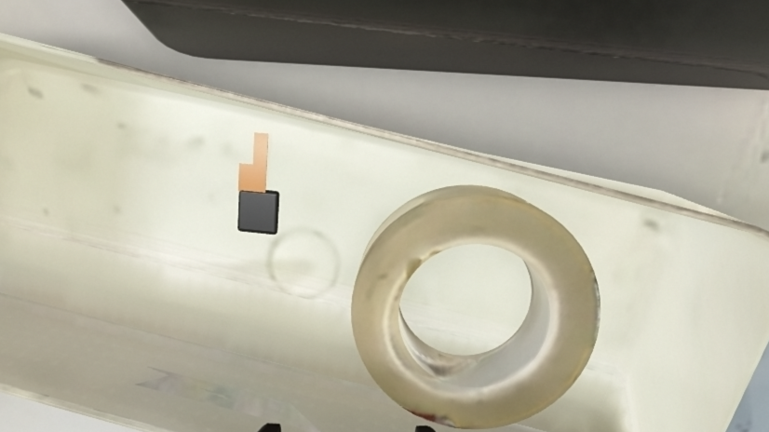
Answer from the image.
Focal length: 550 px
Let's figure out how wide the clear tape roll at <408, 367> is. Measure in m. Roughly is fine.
Best guess: 0.06 meters.

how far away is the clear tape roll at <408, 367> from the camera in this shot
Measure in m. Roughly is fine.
Looks like 0.14 meters.

